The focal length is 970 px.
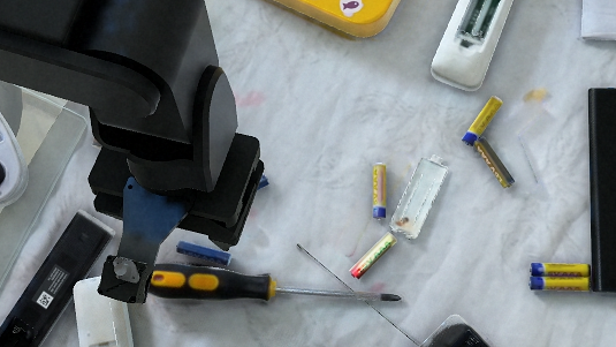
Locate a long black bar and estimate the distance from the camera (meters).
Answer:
(606, 122), 0.761 meters

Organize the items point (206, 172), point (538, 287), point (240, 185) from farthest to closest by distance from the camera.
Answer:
point (538, 287) > point (240, 185) > point (206, 172)

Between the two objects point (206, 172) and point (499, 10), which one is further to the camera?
point (499, 10)

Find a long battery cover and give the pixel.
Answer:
(428, 189)

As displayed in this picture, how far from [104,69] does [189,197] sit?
154mm

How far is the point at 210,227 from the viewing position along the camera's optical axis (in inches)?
25.22

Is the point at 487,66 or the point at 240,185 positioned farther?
the point at 487,66

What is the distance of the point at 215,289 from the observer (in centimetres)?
74.2

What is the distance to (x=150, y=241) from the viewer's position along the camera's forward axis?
60.9 cm

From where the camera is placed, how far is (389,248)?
754 millimetres

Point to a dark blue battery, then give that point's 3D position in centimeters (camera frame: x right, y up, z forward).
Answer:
(221, 255), at (-6.8, -6.4, 76.1)

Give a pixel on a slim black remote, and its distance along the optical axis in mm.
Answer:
[12, 338], 769 mm

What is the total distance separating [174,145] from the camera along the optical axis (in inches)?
23.27

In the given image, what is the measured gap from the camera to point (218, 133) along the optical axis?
0.59m

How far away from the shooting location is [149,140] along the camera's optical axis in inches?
23.36

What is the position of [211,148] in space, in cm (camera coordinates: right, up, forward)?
(-5.8, 1.5, 57.9)

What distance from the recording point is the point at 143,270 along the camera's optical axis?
58.9 cm

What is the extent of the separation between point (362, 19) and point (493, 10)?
106mm

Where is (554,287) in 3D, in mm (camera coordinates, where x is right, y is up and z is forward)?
(184, -85, 734)

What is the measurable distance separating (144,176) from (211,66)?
0.09 meters

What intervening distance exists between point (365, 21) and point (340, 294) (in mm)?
214

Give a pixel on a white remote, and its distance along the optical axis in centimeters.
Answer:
(461, 65), 76.5 centimeters
